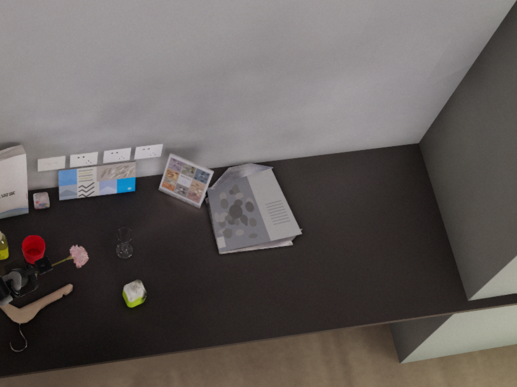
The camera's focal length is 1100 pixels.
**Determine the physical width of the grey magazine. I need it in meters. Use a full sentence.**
The real width of the grey magazine is roughly 0.26 meters.

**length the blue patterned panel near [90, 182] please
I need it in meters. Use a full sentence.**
The estimate for the length of the blue patterned panel near [90, 182] is 0.25 meters.

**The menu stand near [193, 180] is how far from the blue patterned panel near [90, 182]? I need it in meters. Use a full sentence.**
In the real scene, the blue patterned panel near [90, 182] and the menu stand near [193, 180] are separated by 0.33 meters, point to point.

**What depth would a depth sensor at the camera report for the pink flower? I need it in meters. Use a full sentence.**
The distance from the camera to the pink flower is 3.31 meters.

